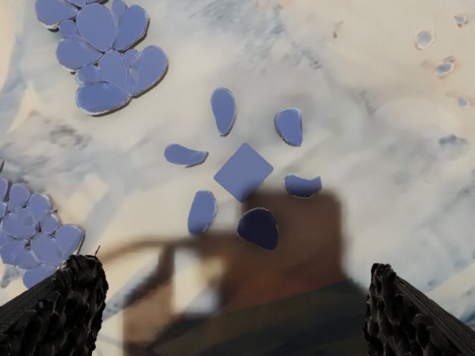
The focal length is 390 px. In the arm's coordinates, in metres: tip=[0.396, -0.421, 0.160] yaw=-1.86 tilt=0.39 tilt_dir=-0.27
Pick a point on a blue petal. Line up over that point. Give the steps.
Blue petal: at (130, 24)
Where the gripper would land: (238, 206)
Gap right in the image ≈ -0.049 m
Gap up in the image ≈ 0.079 m
Image right, in the arm's axes = (cos(yaw), sin(yaw)) = (cos(-1.86), sin(-1.86)) = (-0.285, -0.958)
Image up, in the arm's axes = (-sin(yaw), cos(yaw)) = (0.958, -0.285)
Move = gap right · image right + gap up · image up = -0.049 · (-0.285, -0.958) + 0.079 · (0.958, -0.285) = (0.090, 0.024) m
Goal = tip + move = (0.396, -0.421) + (0.090, 0.024) = (0.486, -0.397) m
Distance to move = √(0.090² + 0.024²) = 0.093 m
Lined up before the move (within 0.02 m)? 0.093 ≥ 0.02, so no
